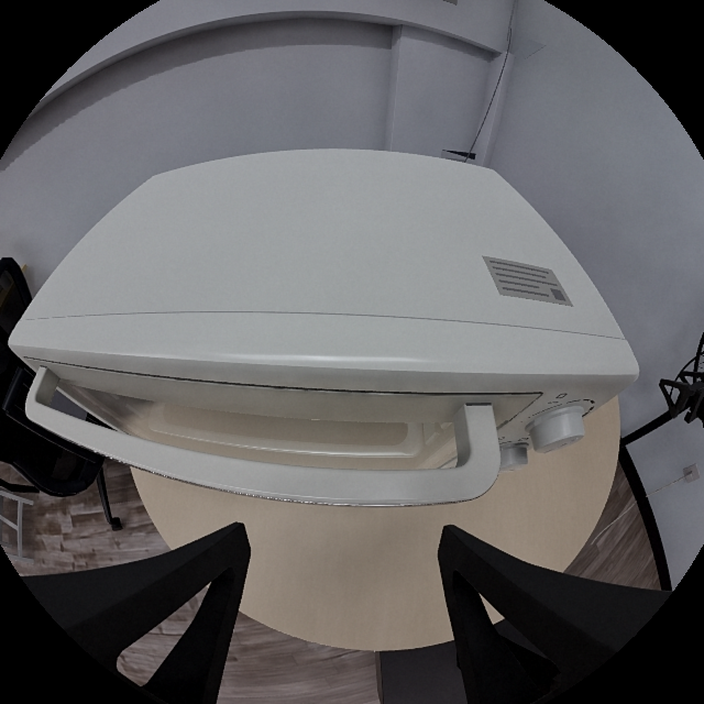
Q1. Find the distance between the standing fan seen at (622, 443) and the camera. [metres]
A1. 0.782

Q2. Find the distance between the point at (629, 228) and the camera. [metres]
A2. 0.686

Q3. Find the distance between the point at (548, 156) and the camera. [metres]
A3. 0.929

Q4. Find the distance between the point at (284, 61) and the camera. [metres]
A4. 0.720

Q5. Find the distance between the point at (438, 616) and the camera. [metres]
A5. 0.210

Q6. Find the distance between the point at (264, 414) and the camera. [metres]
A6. 0.123

